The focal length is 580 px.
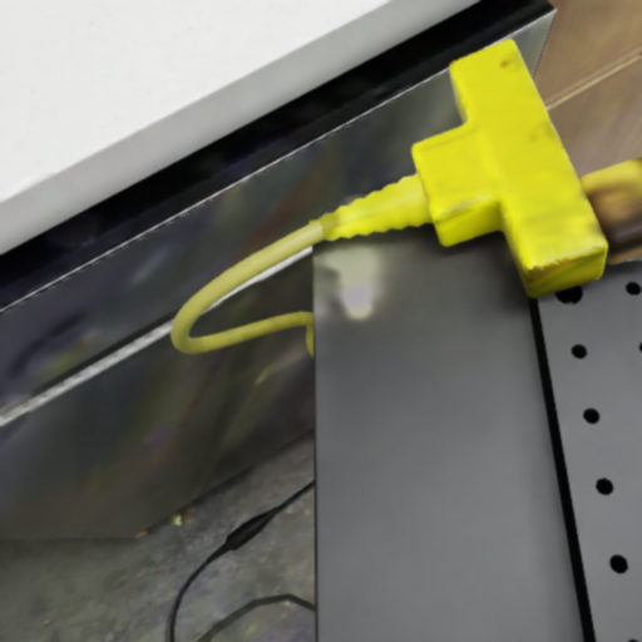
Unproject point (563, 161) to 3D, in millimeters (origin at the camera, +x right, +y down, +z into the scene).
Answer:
(91, -60, 217)

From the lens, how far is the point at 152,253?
0.340m

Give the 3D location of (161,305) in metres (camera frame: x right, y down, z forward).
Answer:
(-0.108, -0.011, 0.392)

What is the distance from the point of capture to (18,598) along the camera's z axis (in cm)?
103.3

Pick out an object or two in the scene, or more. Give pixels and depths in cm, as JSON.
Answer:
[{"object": "yellow power strip", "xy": [474, 161], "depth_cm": 23.1}]

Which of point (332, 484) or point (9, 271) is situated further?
point (9, 271)

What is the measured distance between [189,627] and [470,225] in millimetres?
983

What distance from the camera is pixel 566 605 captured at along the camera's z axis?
203 millimetres

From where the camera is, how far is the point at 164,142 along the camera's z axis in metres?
0.285

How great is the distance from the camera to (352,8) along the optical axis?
28.9cm

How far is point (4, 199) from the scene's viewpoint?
0.263m

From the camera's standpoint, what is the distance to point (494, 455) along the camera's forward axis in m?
0.225

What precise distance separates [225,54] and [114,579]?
3.297 feet

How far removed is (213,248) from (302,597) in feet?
2.661

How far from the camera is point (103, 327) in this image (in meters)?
0.377

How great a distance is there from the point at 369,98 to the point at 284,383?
40.3 cm

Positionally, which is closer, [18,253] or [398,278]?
[398,278]

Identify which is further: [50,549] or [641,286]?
[50,549]
